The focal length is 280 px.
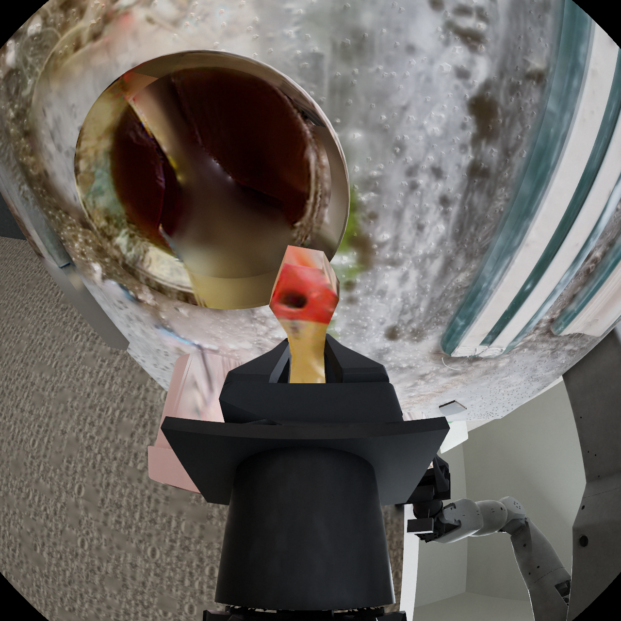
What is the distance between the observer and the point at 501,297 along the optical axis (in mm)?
243

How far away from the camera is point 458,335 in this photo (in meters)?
0.304

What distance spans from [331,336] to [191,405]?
24.5 centimetres

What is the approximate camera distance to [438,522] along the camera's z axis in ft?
1.339

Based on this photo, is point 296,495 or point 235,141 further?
point 235,141

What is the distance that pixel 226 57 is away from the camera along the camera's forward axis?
9.0 centimetres

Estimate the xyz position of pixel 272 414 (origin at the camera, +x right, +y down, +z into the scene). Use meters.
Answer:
(-0.014, 0.039, 0.098)

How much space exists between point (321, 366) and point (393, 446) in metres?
0.112

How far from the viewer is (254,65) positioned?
9.5 cm

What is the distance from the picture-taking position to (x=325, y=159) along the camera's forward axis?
15.6 cm

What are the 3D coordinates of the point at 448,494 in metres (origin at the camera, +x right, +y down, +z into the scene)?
(0.244, 0.327, 0.380)

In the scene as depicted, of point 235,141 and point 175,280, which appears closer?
point 235,141

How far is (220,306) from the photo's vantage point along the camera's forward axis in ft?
0.780

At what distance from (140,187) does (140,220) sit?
32mm

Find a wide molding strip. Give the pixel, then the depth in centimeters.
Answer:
(589, 304), 22.7 centimeters

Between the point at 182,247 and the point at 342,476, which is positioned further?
the point at 182,247

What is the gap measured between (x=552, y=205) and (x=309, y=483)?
0.828ft

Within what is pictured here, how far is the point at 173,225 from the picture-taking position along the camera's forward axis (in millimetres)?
201
